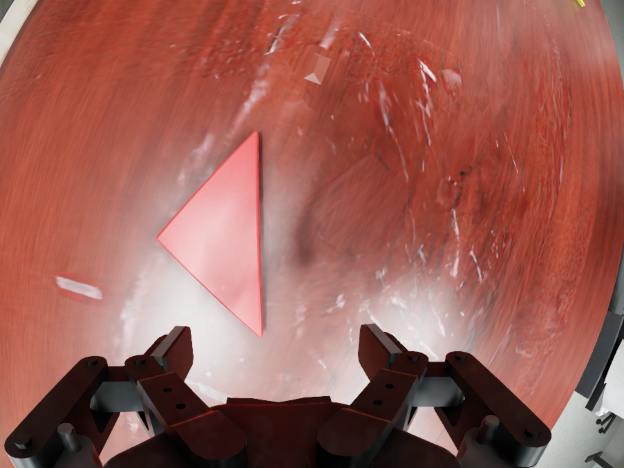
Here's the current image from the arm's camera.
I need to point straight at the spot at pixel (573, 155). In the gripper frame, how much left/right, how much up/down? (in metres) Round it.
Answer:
0.32 metres right / 0.14 metres up.
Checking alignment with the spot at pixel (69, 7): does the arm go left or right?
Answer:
Left.
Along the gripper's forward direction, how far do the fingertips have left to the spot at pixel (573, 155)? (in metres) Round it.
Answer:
0.04 metres.
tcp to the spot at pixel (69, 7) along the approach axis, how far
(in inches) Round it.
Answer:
2 inches.
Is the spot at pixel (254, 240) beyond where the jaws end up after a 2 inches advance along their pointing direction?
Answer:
No.
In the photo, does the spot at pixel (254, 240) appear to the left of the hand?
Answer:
Yes.
